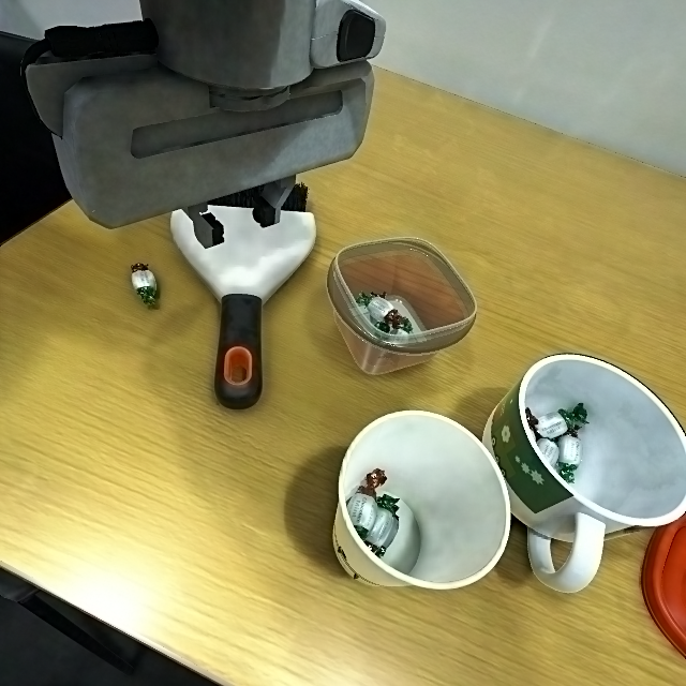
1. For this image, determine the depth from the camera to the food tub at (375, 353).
That's 33.2cm.
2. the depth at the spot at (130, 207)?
23.3cm, roughly.
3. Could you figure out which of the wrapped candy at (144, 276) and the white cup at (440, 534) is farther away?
The wrapped candy is the more distant one.
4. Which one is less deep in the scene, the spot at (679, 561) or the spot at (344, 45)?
The spot at (344, 45), it seems.
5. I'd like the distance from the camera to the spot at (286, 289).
42.1cm.
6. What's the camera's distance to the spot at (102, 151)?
Depth: 20.3cm.
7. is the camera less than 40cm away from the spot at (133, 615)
yes
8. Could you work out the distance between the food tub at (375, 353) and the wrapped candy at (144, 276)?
22.3cm
